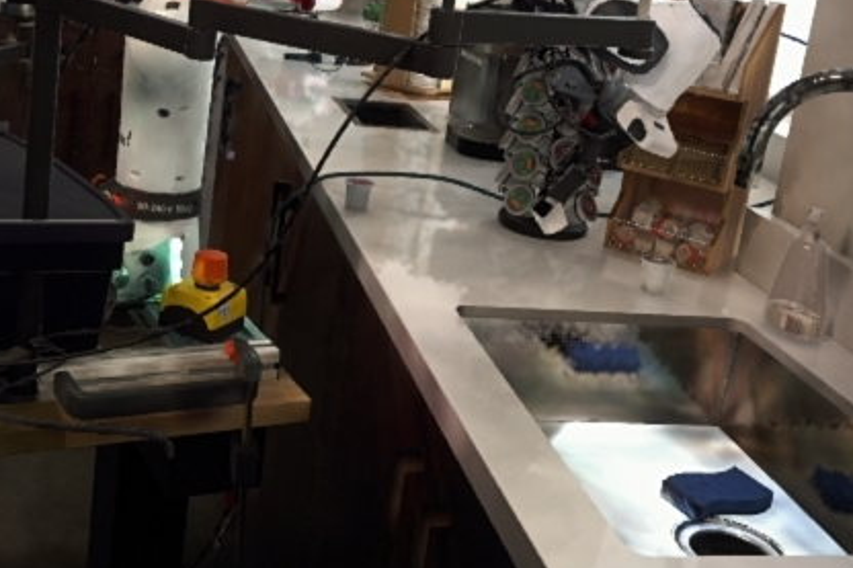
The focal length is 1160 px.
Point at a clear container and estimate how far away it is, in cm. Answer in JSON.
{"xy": [804, 286], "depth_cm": 150.7}
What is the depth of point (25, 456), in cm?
264.6
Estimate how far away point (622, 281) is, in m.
1.659
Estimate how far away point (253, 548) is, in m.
2.407
